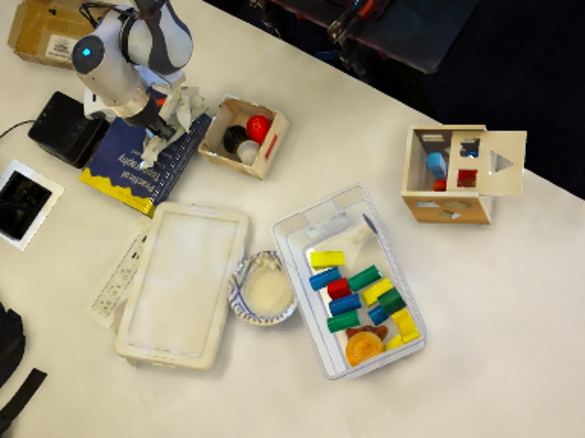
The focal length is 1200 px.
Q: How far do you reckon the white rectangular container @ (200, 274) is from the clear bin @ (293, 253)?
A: Approx. 0.20 m
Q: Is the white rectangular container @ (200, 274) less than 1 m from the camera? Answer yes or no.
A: No
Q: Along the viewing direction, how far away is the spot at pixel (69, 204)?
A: Approx. 2.54 m
